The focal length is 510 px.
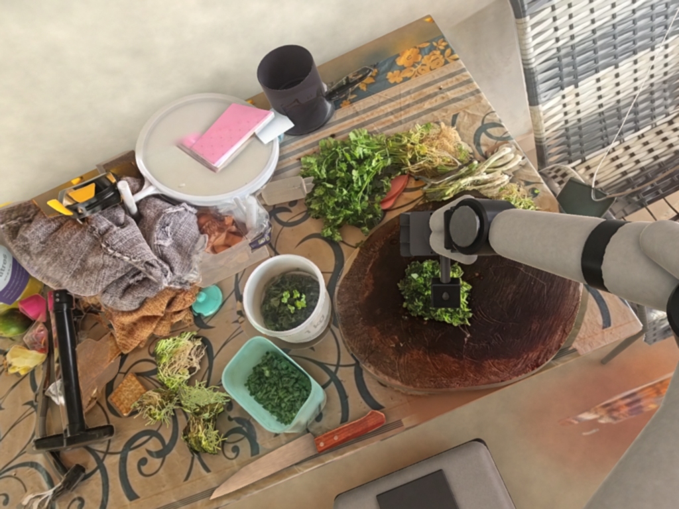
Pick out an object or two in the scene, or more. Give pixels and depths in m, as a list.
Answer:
- mint green plastic container (240,369): 0.902 m
- pink notebook (233,137): 1.084 m
- long black bar (63,348): 0.998 m

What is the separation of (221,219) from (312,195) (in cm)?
19.7

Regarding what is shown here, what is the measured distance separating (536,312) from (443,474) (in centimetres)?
74.8

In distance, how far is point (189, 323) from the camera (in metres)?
1.04

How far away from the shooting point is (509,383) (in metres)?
0.86

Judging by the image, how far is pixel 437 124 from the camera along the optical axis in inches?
42.72

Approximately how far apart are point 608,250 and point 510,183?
0.61m

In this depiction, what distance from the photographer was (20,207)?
3.421ft

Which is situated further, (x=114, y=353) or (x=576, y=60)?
(x=576, y=60)

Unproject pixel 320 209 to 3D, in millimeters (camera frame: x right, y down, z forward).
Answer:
(-39, -92, 1051)

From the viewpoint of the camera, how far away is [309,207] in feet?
3.54

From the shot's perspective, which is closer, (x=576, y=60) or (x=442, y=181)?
(x=442, y=181)

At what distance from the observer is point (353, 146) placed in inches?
42.69

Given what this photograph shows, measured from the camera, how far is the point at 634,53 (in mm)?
1329

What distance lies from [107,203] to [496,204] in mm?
729

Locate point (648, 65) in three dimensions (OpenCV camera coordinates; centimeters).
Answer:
(81.4, -50.0, 135.6)

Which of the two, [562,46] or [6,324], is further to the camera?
[562,46]

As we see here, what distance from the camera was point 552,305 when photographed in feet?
2.80
